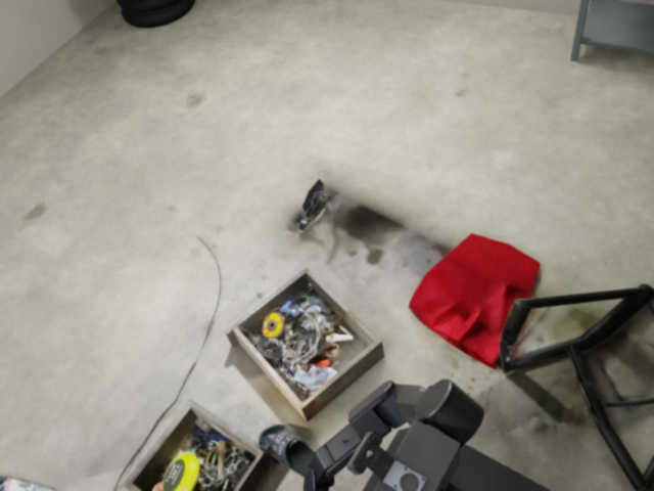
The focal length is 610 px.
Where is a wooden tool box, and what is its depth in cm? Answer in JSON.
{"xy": [321, 401], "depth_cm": 212.9}
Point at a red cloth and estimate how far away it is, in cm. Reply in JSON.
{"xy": [463, 278], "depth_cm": 235.9}
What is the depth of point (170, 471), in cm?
203.2
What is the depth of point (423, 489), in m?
1.246
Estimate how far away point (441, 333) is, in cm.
225.2
